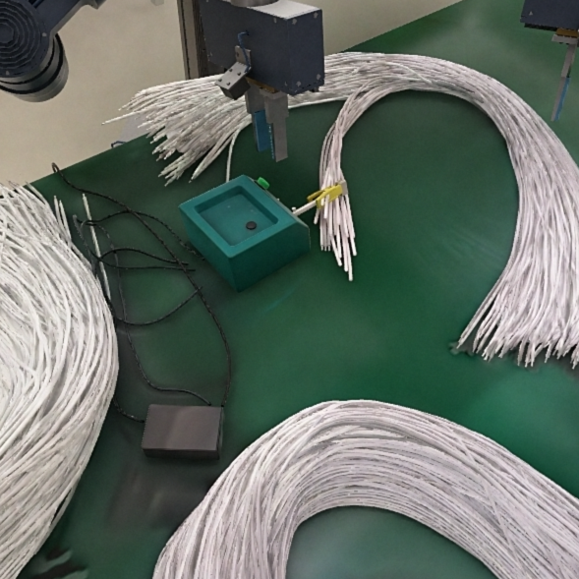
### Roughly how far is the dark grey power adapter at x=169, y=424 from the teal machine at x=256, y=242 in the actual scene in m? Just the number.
0.209

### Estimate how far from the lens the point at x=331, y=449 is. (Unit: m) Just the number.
0.535

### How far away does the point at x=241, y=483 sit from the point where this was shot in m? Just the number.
0.507

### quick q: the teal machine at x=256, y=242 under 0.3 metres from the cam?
Nope

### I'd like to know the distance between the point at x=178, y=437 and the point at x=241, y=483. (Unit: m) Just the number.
0.094

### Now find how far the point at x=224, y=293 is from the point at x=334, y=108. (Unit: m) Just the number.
0.369

